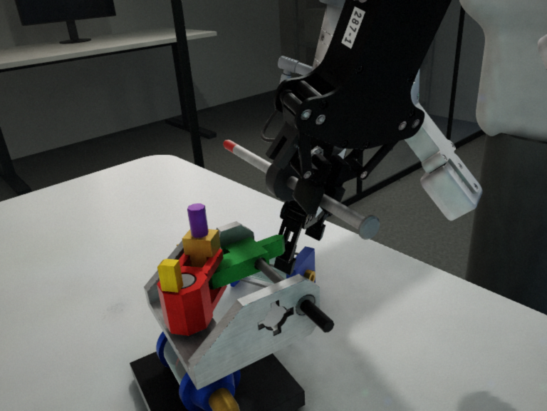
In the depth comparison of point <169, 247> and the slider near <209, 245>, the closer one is the slider near <209, 245>.
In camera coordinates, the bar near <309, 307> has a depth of 0.327 m.
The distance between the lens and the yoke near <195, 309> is 0.332 m.
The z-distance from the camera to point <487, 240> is 0.711 m.
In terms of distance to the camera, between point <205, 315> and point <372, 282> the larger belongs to point <372, 282>.
